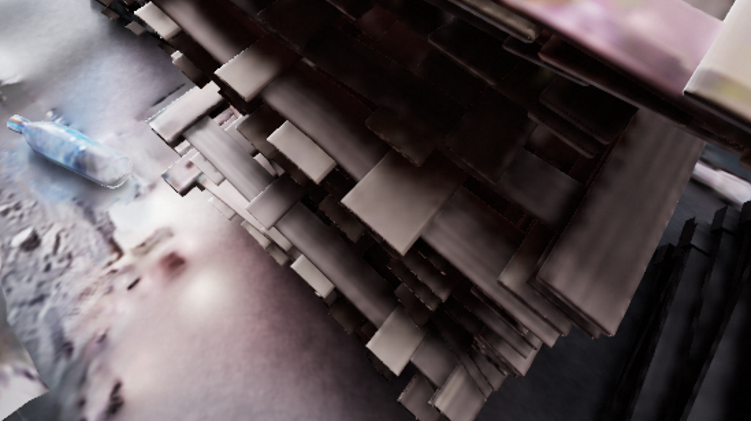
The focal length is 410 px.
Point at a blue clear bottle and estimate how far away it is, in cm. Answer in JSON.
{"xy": [96, 153], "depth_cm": 47.9}
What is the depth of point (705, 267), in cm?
40.2
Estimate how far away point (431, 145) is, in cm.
17.9
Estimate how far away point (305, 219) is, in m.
0.309
